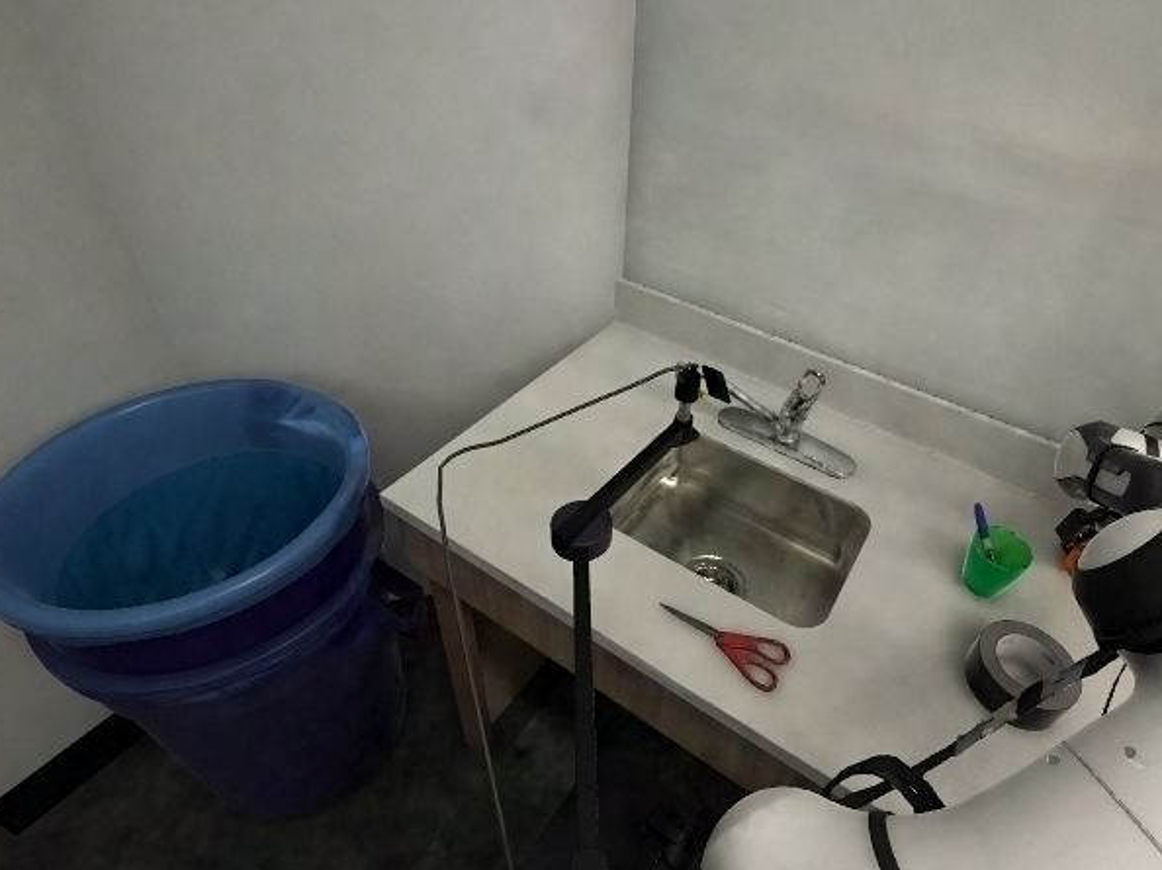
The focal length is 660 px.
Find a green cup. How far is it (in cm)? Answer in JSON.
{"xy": [1010, 565], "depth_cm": 92.2}
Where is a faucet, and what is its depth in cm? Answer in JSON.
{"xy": [759, 431], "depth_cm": 113.4}
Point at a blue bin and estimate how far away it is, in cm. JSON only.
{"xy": [178, 554], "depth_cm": 130.8}
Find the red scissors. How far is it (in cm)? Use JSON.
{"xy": [732, 652], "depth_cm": 81.4}
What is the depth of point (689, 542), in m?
1.15
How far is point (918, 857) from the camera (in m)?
0.36
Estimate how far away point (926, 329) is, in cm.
106.5
